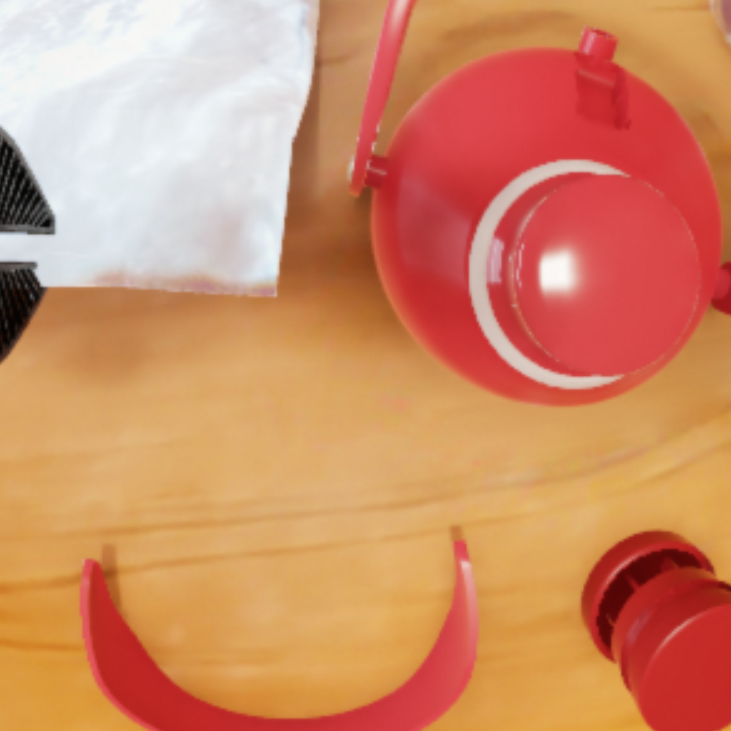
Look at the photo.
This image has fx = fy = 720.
From the camera, how far is pixel [155, 28]?
a) 221 millimeters
b) 363 millimeters
a
Which of pixel [270, 26] or pixel [679, 547] is the shorter distance from the camera?
a) pixel [679, 547]
b) pixel [270, 26]
b
Report the depth value at the red rounded container seen at [475, 173].
a) 207 millimeters
b) 102 millimeters
c) 25 millimeters
d) 51 millimeters
a
